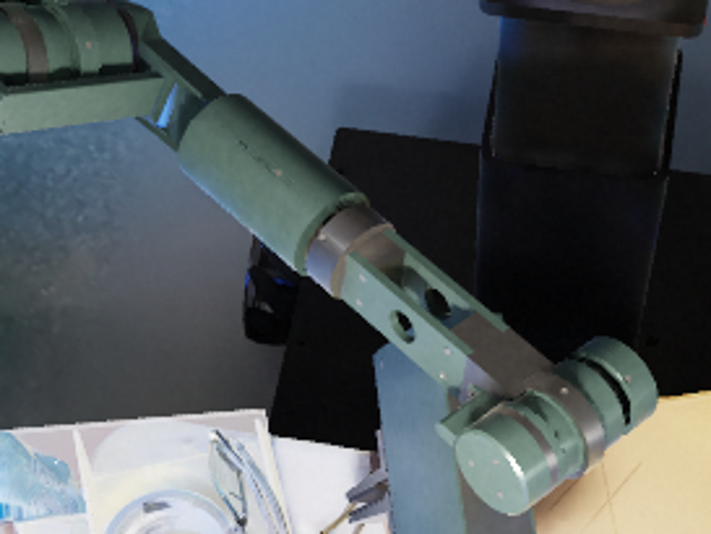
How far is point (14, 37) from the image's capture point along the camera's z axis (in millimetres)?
986

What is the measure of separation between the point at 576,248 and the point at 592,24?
285 mm

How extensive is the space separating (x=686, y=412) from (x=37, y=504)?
16.81 inches

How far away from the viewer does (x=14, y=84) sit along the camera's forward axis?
98.6cm

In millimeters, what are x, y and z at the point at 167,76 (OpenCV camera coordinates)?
(-102, -104, 1043)

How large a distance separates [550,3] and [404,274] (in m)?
0.370

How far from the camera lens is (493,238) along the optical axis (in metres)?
1.545

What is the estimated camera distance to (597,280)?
1570 millimetres

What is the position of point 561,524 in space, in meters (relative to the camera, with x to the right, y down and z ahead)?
(0.129, 0.162, 1.236)

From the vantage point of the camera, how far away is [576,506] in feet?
4.077

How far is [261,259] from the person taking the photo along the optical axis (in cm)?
222.6

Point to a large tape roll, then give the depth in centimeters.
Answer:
(147, 519), 122.3 centimeters

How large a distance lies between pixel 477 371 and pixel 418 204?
1169mm

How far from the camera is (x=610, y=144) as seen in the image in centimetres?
142.5

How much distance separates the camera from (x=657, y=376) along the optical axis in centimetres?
197.3
